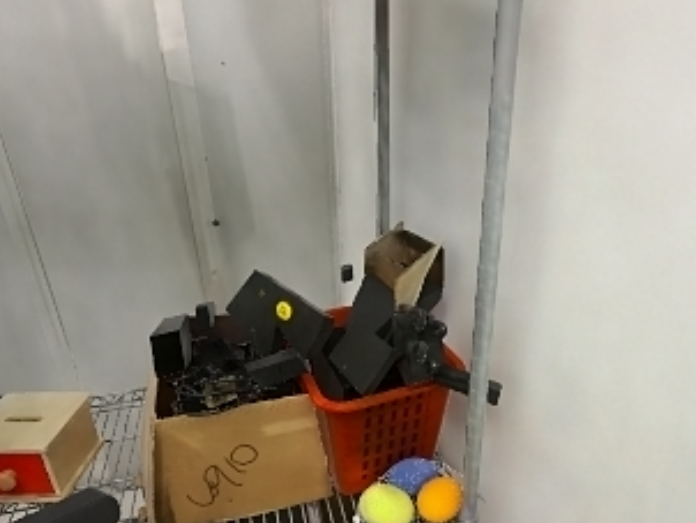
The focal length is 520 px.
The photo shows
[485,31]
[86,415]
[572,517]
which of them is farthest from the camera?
[86,415]

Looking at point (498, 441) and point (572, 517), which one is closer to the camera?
point (572, 517)

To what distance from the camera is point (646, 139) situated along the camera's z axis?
1.486 feet

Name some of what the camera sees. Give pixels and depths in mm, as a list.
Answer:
- drawer toy (12, 448): 822 mm

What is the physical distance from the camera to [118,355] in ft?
5.473

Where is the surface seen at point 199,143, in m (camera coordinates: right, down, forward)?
(-0.393, -0.313, 1.514)

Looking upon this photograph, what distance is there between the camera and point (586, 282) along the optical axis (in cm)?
54.7

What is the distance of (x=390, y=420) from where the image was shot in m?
0.765

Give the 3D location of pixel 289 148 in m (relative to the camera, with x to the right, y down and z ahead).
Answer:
(-0.154, -0.320, 1.581)

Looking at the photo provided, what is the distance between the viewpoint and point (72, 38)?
4.501 ft

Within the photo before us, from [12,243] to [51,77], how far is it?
0.449 m

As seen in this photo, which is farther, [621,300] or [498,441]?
[498,441]

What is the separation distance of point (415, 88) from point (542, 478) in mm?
687

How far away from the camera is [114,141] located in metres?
1.467

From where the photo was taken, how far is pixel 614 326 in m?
0.510

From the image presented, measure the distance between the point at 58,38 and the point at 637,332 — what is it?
143.5 cm

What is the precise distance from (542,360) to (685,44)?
383mm

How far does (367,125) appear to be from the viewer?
127.6 cm
